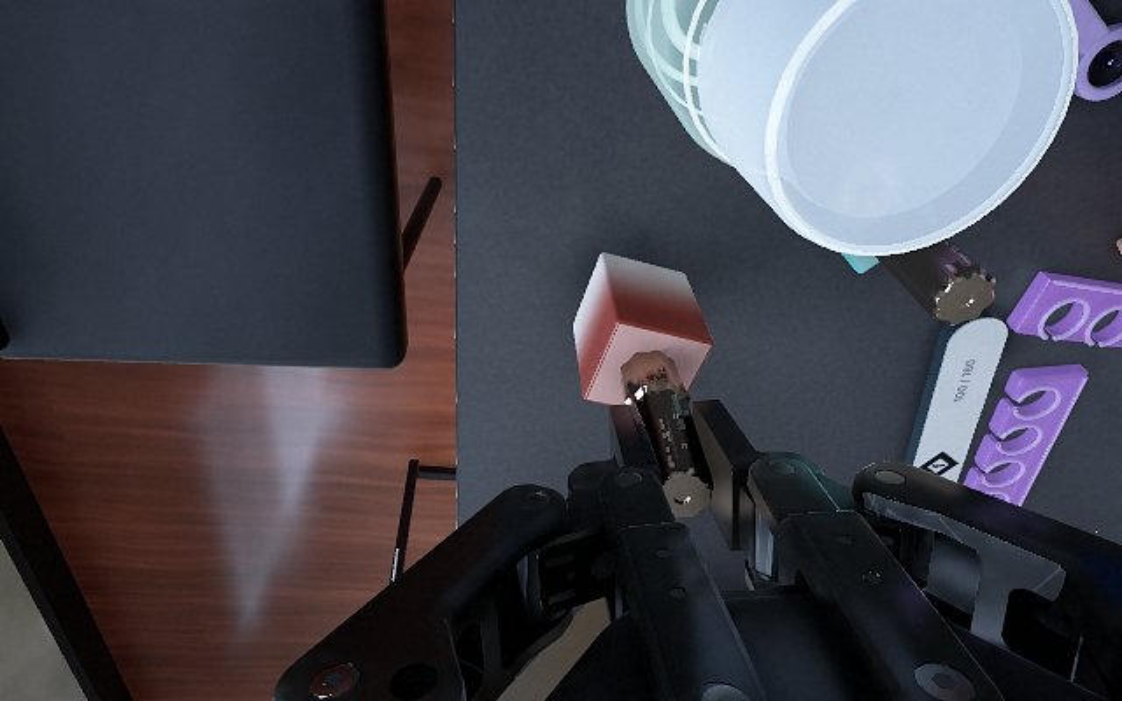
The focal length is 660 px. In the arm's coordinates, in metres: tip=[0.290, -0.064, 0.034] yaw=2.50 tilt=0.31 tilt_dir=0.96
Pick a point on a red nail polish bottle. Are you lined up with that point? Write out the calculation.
Red nail polish bottle: pixel (640, 321)
Where the gripper would land: (648, 377)
Gap right in the picture ≈ -0.002 m
Gap up in the picture ≈ 0.018 m
Picture right, in the arm's axes = (cos(yaw), sin(yaw)) = (cos(2.50), sin(2.50)) = (-0.801, 0.598)
Picture up, in the arm's axes = (-sin(yaw), cos(yaw)) = (-0.598, -0.801)
Move = gap right × picture right + gap up × picture up = -0.002 × (-0.801, 0.598) + 0.018 × (-0.598, -0.801) = (-0.009, -0.016) m
New position = tip + move = (0.290, -0.064) + (-0.009, -0.016) = (0.281, -0.080) m
Distance to move = √((-0.009)² + (-0.016)²) = 0.018 m
Lined up (within 0.02 m)? 0.018 < 0.02, so yes
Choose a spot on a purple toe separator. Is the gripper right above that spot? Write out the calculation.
Purple toe separator: pixel (1043, 421)
Where the gripper would land: (648, 377)
Gap right in the picture ≈ 0.182 m
Gap up in the picture ≈ -0.080 m
Picture right, in the arm's axes = (cos(yaw), sin(yaw)) = (cos(2.50), sin(2.50)) = (-0.801, 0.598)
Picture up, in the arm's axes = (-sin(yaw), cos(yaw)) = (-0.598, -0.801)
Move = gap right × picture right + gap up × picture up = 0.182 × (-0.801, 0.598) + (-0.080) × (-0.598, -0.801) = (-0.098, 0.173) m
New position = tip + move = (0.290, -0.064) + (-0.098, 0.173) = (0.192, 0.109) m
Distance to move = √((-0.098)² + 0.173²) = 0.199 m
Lined up (within 0.02 m)? 0.199 ≥ 0.02, so no
